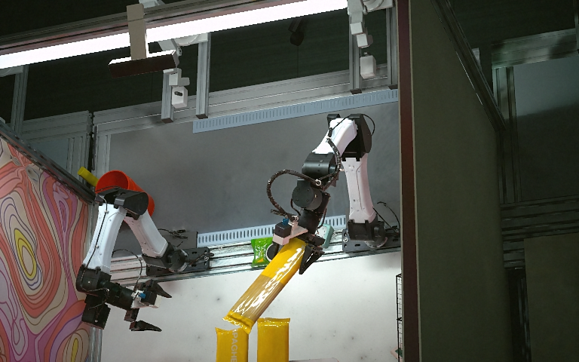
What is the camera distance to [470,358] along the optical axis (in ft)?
9.737

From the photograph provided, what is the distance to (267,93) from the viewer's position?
4011mm

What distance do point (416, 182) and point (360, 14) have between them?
3.898 ft

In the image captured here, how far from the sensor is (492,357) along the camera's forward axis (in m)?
3.228

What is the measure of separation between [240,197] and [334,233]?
331 millimetres

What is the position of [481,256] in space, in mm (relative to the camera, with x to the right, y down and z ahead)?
(474, 185, 3258)

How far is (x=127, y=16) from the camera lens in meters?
3.058

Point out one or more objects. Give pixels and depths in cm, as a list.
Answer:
- yellow pasta bag (252, 297): 317.7 cm

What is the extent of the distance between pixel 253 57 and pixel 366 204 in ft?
5.289

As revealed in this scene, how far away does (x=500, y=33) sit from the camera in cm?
468.1

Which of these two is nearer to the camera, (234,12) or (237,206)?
(234,12)

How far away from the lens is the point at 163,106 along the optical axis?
13.407 ft

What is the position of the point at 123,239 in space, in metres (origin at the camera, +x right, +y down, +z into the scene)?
(-0.503, 0.177, 3.987)

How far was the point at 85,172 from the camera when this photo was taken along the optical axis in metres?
4.024

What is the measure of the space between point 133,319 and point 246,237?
0.473m

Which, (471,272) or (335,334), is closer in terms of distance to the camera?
(471,272)

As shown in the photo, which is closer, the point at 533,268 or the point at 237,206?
the point at 533,268

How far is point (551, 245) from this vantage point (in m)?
3.512
